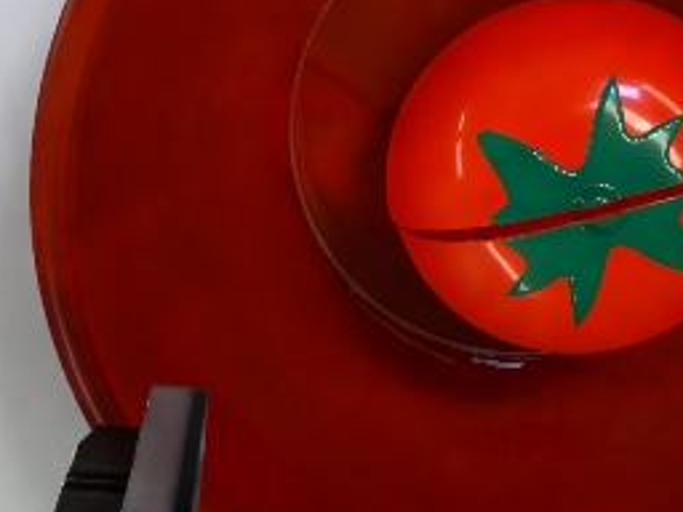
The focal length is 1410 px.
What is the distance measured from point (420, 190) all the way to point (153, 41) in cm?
4.8

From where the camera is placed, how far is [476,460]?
264 millimetres

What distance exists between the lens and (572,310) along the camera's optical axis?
221 mm

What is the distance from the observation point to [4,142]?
26.1cm

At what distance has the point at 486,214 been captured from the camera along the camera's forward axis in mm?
215

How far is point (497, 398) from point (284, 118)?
0.219ft

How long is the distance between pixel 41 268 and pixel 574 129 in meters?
0.08

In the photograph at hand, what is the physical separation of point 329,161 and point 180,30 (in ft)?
0.15

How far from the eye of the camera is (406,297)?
268mm

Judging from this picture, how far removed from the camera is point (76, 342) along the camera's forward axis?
0.21m

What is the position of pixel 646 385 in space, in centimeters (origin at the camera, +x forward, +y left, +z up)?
(26.8, -5.6, -2.4)

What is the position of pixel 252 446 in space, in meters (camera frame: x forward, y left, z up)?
(0.243, 0.015, -0.033)

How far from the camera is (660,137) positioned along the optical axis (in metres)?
0.21

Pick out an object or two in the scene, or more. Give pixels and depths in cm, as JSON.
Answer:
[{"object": "red toy tomato", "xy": [502, 116], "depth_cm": 21.3}]

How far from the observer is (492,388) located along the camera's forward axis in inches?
10.64
